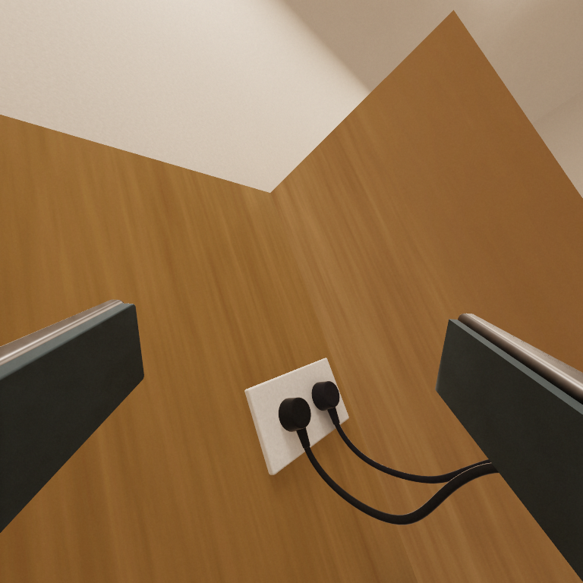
Q1. What's the z-distance of the black power cable at pixel (325, 396) from the camera in mm? Number only.
A1. 341

Q2. How much farther away does the spot at pixel (371, 464) sit than the spot at pixel (467, 375) in mm? Number only.
A2. 255

Q3. Is distance camera to the spot at pixel (502, 357) smaller than 88 millimetres?
A3. Yes

Q4. Taking 16 millimetres as the threshold, is the spot at pixel (575, 473) beyond it from the camera?
A4. Yes

